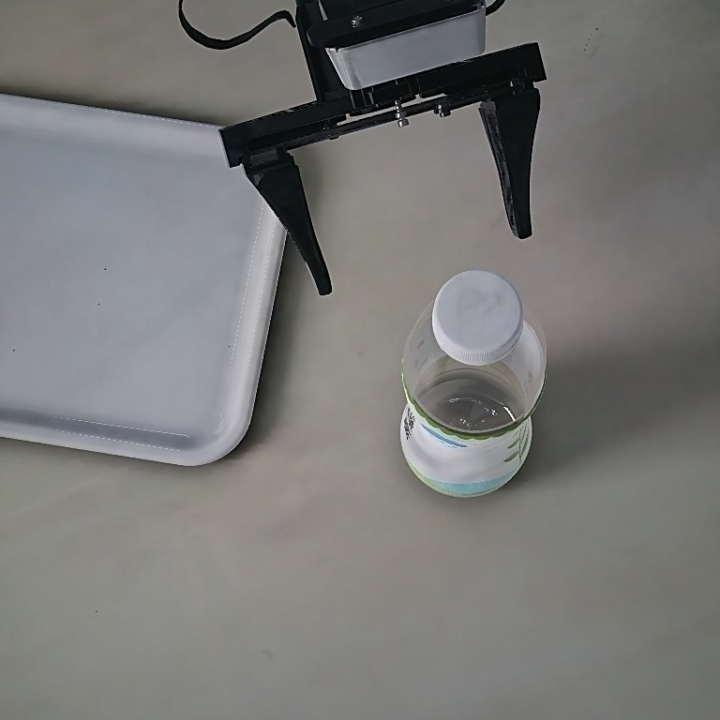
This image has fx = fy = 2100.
Q: How much is the distance from the white bottle cap at (468, 303) to the point at (28, 195)?
A: 35.6 centimeters B: 25.4 centimeters
A: A
Q: How much is the distance from the point at (481, 133) to the point at (159, 532)?
A: 29.2 centimeters B: 42.1 centimeters
A: A
Q: How much is the distance from the point at (560, 229) to the point at (134, 212)?
A: 11.9 centimeters B: 48.4 centimeters C: 97.7 centimeters D: 24.0 centimeters
A: D
Q: How much is the distance from the point at (693, 356) to the point at (624, 150)?
A: 8.0 centimeters B: 32.2 centimeters C: 20.2 centimeters D: 12.7 centimeters
A: D
Q: does the white bottle cap at (468, 303) sit closer to the lens than the point at (134, 212) does
A: No B: Yes
A: B
Q: What's the camera's distance to the point at (159, 532)?
A: 113.6 centimeters B: 13.2 centimeters C: 55.4 centimeters D: 27.0 centimeters
A: A
Q: Checking: how far is the point at (624, 150) from my camera right now?
A: 119.6 centimeters B: 28.0 centimeters C: 57.8 centimeters
A: A
